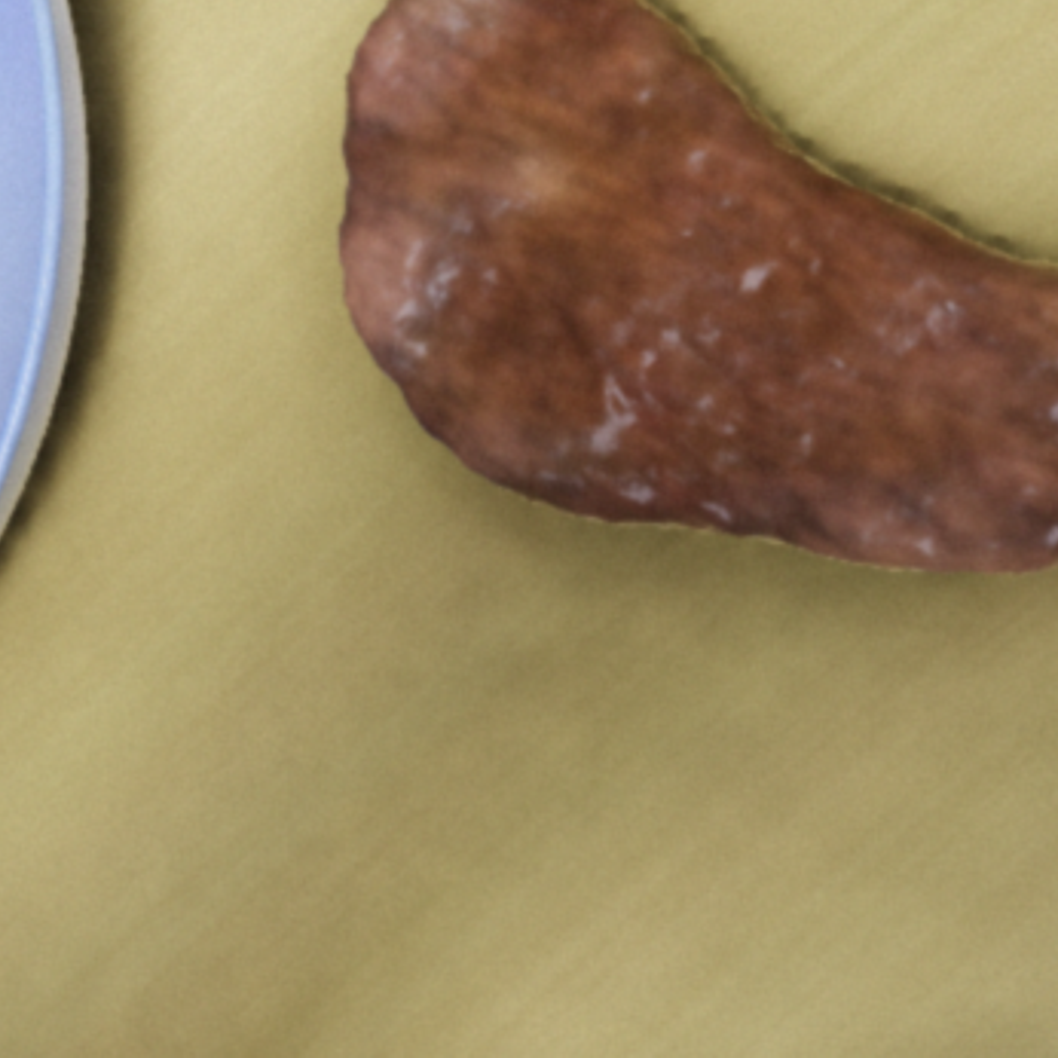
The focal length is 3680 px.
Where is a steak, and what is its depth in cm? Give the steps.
Position in the image: (640, 310)
Edge pixels: (633, 525), (828, 171)
Size in pixels = √((828 - 633)² + (525 - 171)²) = 404 px
Physical size ≈ 5.5 cm
Distance = focal length · physical size / size in pixels = 3680 · 5.5 / 404 = 50.1 cm
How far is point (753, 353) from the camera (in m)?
0.49
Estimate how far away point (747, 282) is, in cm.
48.9
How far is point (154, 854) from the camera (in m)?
0.54
